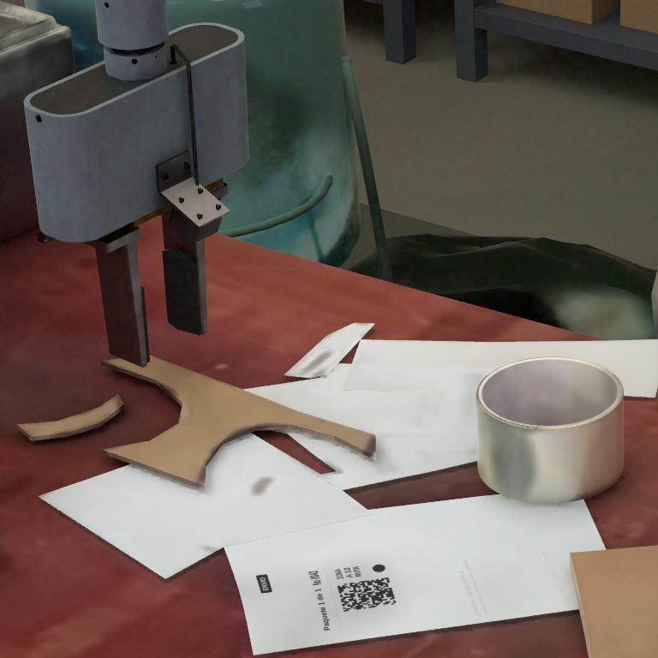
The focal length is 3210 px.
Input: Give the depth of the cut paper at pixel (290, 502) relative to the camera.
a. 1.87 meters b. 2.93 meters c. 7.20 meters d. 4.59 meters
Output: a.
Input: Does a 0.18 meters opening suffice to grasp the tape roll across its width?
a. No b. Yes
Output: b.
